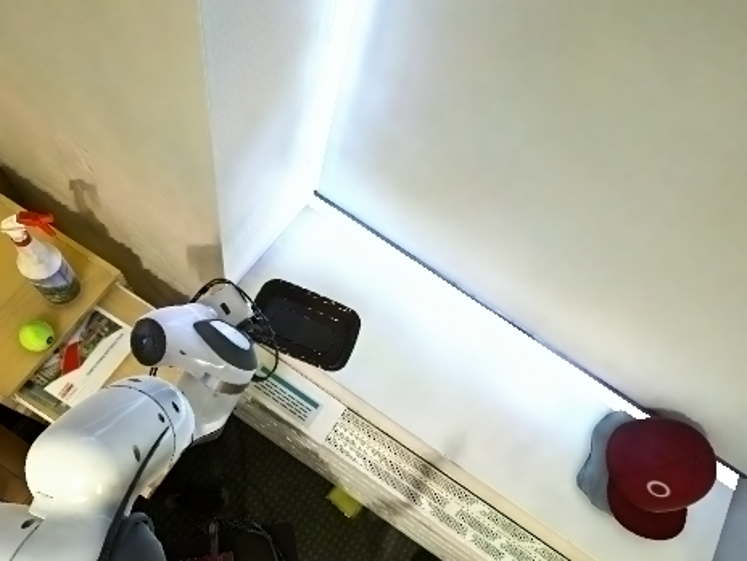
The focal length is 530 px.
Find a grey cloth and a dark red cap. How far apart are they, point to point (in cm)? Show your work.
Grey cloth: at (594, 474), depth ≈ 123.6 cm
Dark red cap: at (639, 460), depth ≈ 116.3 cm
Gap across the image ≈ 8.2 cm
Depth gap = 123.6 − 116.3 = 7.3 cm
Total distance = √(gap across the image² + depth gap²) = √(8.2² + 7.3²) = 11.0 cm
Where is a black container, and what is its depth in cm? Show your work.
Position in the image: (314, 316)
Edges: (290, 355), (316, 293)
Size in pixels = √((316 − 290)² + (355 − 293)²) = 67 px
Physical size ≈ 14.1 cm
Depth = focal length × physical size / size in pixels = 530 × 14.1 / 67 = 111.5 cm
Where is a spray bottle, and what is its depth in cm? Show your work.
Position in the image: (42, 261)
Edges: (32, 284), (62, 256)
Size in pixels = √((62 − 32)² + (284 − 256)²) = 41 px
Physical size ≈ 8.3 cm
Depth = focal length × physical size / size in pixels = 530 × 8.3 / 41 = 107.3 cm
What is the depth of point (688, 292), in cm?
94.7
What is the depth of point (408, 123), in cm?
100.1
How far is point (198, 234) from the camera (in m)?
1.063
